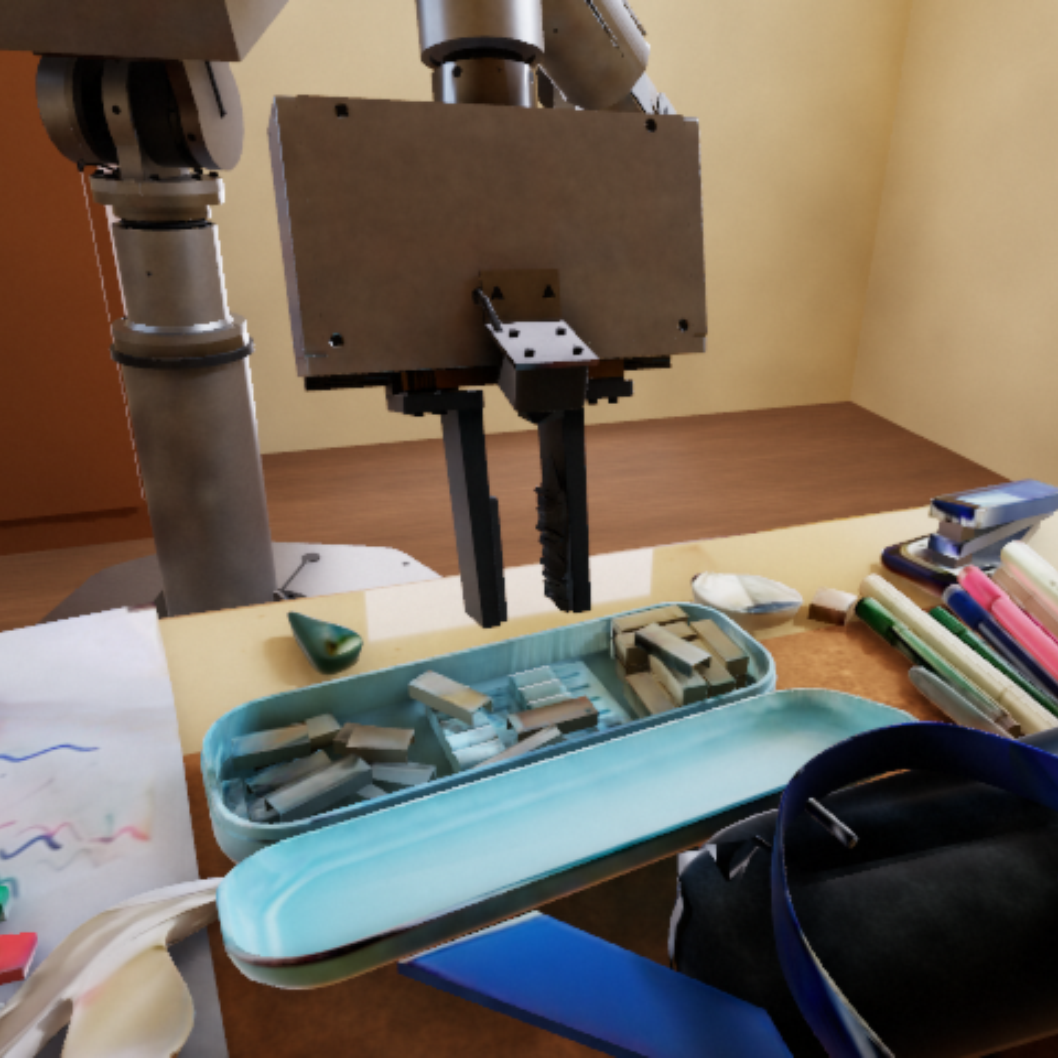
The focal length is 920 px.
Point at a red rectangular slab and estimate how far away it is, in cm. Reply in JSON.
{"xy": [3, 955], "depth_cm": 25.7}
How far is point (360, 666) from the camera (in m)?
0.405
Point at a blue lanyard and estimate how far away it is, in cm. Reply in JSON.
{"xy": [838, 763], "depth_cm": 25.6}
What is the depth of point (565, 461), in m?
0.332
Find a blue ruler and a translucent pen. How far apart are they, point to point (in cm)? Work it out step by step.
Blue ruler: pixel (657, 1021), depth ≈ 20.0 cm
Translucent pen: pixel (948, 697), depth ≈ 38.8 cm
Gap in the image plane ≈ 13.5 cm
Depth gap = 38.8 − 20.0 = 18.8 cm
Straight-line distance = √(gap in the image plane² + depth gap²) = √(13.5² + 18.8²) = 23.1 cm
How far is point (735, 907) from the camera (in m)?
0.220
